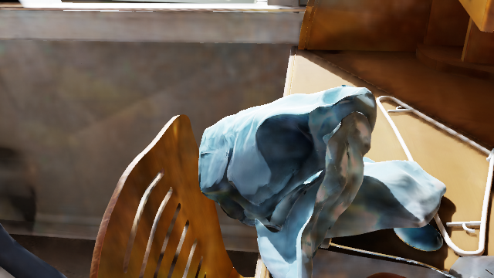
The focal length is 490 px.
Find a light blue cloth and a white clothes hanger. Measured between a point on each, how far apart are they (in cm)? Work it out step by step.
Light blue cloth: at (309, 147), depth ≈ 59.0 cm
White clothes hanger: at (481, 237), depth ≈ 60.2 cm
Offset across the image ≈ 24.1 cm
Depth offset = 60.2 - 59.0 = 1.2 cm
Distance = sqrt(offset across the image^2 + depth offset^2) = sqrt(24.1^2 + 1.2^2) = 24.1 cm
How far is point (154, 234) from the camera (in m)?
0.71
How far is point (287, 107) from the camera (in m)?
0.59
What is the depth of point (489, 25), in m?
0.79
